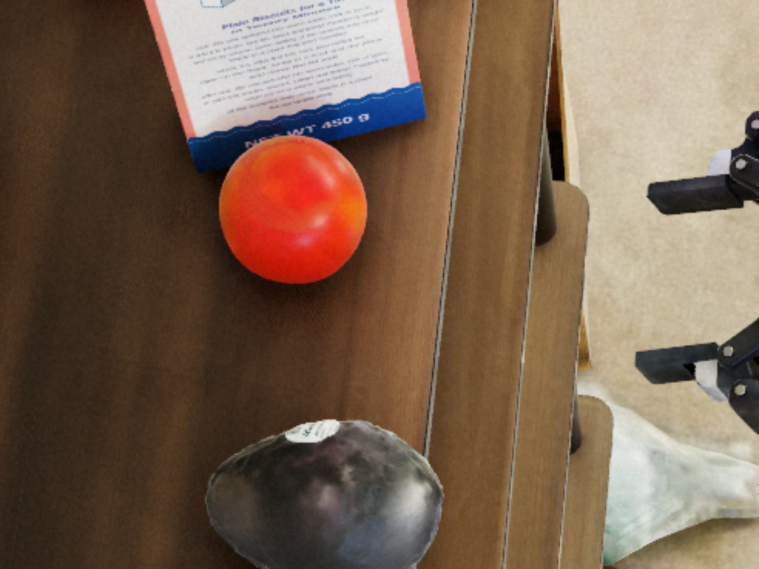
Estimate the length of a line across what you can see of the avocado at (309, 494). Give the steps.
Real span: about 8.8 cm
Endpoints: (206, 494), (443, 494)
Span in pixels = 443 - 206 = 237 px
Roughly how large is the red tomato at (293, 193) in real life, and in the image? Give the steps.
Real span: about 5.7 cm
Endpoints: (293, 136), (293, 283)
Span in pixels = 283 - 136 = 147 px
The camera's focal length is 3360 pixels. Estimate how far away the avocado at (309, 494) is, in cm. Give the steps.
Distance from the camera = focal length * real span / span in pixels = 3360 * 8.8 / 237 = 124.8 cm
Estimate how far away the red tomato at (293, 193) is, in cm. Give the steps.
Distance from the camera = focal length * real span / span in pixels = 3360 * 5.7 / 147 = 130.3 cm
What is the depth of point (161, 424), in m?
1.293
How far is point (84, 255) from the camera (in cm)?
133.2
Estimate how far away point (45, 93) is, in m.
1.370
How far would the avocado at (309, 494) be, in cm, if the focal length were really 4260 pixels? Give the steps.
Distance from the camera = focal length * real span / span in pixels = 4260 * 8.8 / 237 = 158.2 cm
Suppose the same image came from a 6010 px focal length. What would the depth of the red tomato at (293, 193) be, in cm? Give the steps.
Distance from the camera = focal length * real span / span in pixels = 6010 * 5.7 / 147 = 233.0 cm
